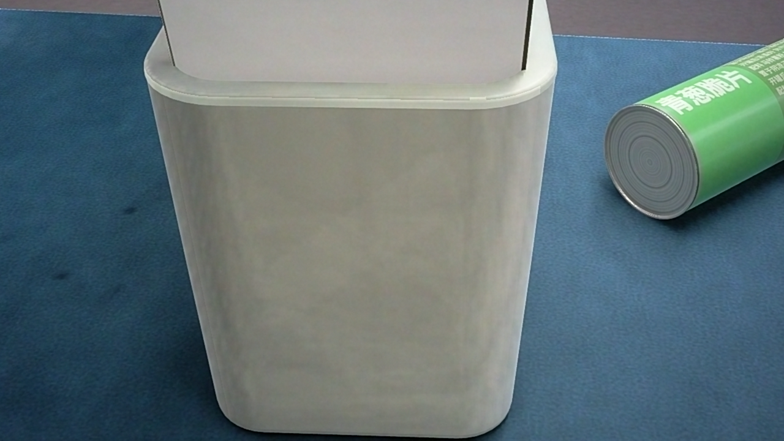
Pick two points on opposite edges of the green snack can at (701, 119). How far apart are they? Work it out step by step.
Actual span ≈ 6.3 cm
Edge pixels: (685, 81), (731, 187)
Apparent span = √((731 − 685)² + (187 − 81)²) = 116 px
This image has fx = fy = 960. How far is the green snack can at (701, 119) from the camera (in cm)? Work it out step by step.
Depth = focal length × actual span / apparent span = 960 × 6.3 / 116 = 52.1 cm
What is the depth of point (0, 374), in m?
0.447
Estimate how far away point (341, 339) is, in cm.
37.6
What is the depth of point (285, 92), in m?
0.311
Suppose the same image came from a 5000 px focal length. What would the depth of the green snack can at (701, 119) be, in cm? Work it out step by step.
Depth = focal length × actual span / apparent span = 5000 × 6.3 / 116 = 271.6 cm
